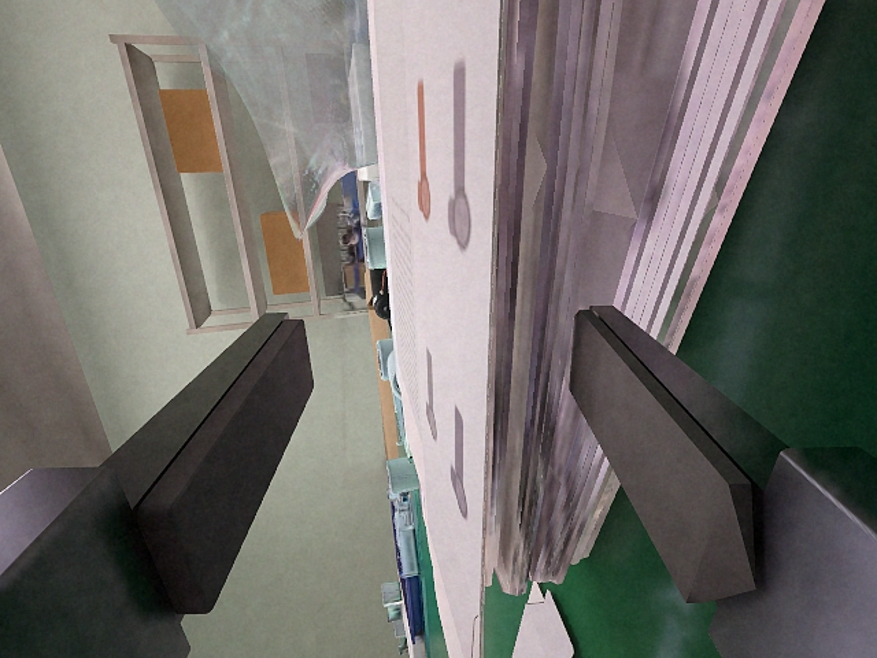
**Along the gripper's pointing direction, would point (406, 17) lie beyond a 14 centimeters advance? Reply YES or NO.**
NO

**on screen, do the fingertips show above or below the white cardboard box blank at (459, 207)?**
below

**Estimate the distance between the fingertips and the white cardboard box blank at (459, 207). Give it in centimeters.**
2.7 centimeters

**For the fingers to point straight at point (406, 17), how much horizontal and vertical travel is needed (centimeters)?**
left 0.7 centimeters; up 6.2 centimeters

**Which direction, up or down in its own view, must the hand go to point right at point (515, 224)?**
up

